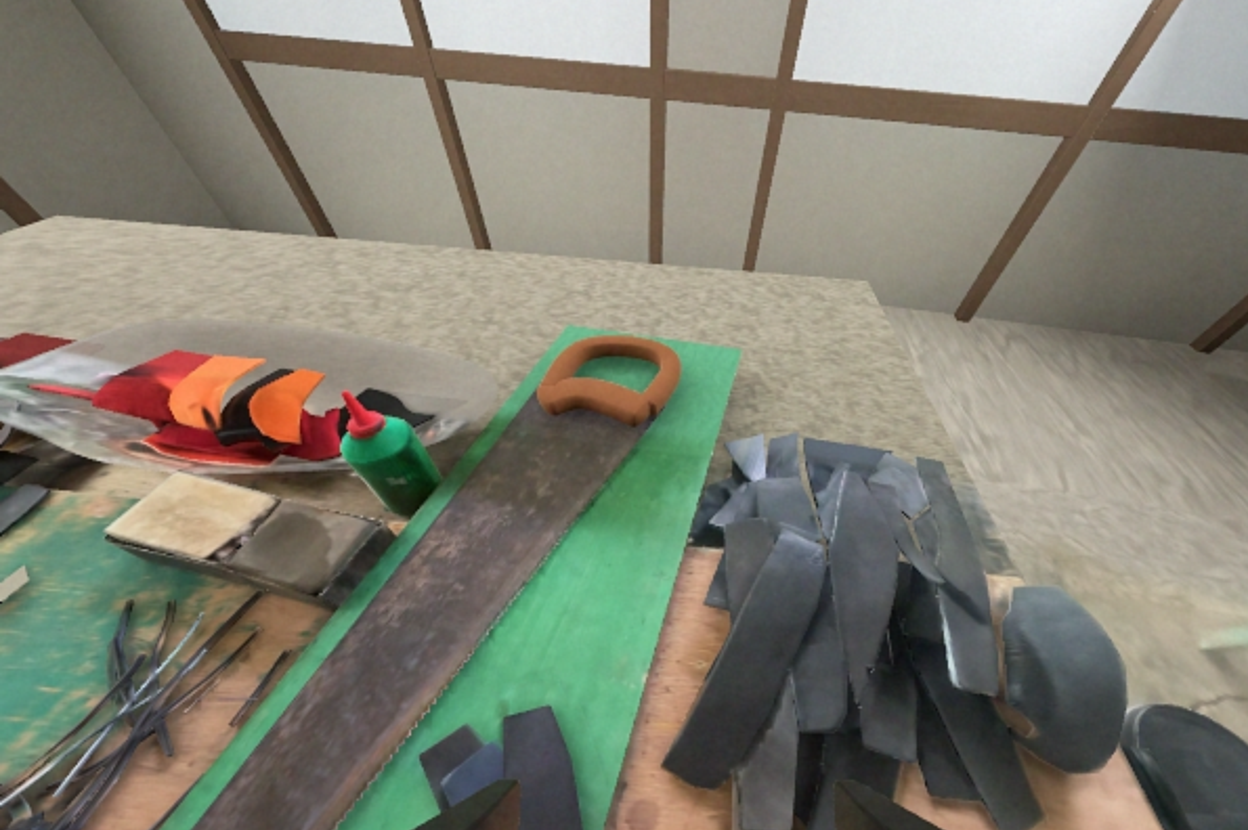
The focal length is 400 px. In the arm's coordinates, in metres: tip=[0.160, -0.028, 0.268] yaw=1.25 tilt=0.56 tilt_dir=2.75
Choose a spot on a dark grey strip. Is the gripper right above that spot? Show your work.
Dark grey strip: pixel (754, 671)
Going straight down, the gripper lands at: (657, 809)
Gap right in the image ≈ 0.055 m
Gap up in the image ≈ 0.063 m
Image right, in the arm's axes = (cos(yaw), sin(yaw)) = (cos(1.25), sin(1.25)) = (0.315, 0.949)
Image up, in the arm's axes = (-sin(yaw), cos(yaw)) = (-0.949, 0.315)
Move = gap right × image right + gap up × image up = 0.055 × (0.315, 0.949) + 0.063 × (-0.949, 0.315) = (-0.042, 0.072) m
New position = tip + move = (0.160, -0.028) + (-0.042, 0.072) = (0.118, 0.044) m
Distance to move = √((-0.042)² + 0.072²) = 0.083 m
Lined up (within 0.02 m)? 0.083 ≥ 0.02, so no
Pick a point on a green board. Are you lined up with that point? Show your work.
Green board: pixel (613, 617)
Going straight down, the gripper lands at: (657, 809)
Gap right in the image ≈ -0.034 m
Gap up in the image ≈ 0.107 m
Image right, in the arm's axes = (cos(yaw), sin(yaw)) = (cos(1.25), sin(1.25)) = (0.315, 0.949)
Image up, in the arm's axes = (-sin(yaw), cos(yaw)) = (-0.949, 0.315)
Move = gap right × image right + gap up × image up = -0.034 × (0.315, 0.949) + 0.107 × (-0.949, 0.315) = (-0.112, 0.001) m
New position = tip + move = (0.160, -0.028) + (-0.112, 0.001) = (0.048, -0.027) m
Distance to move = √((-0.112)² + 0.001²) = 0.112 m
Lined up (within 0.02 m)? 0.112 ≥ 0.02, so no
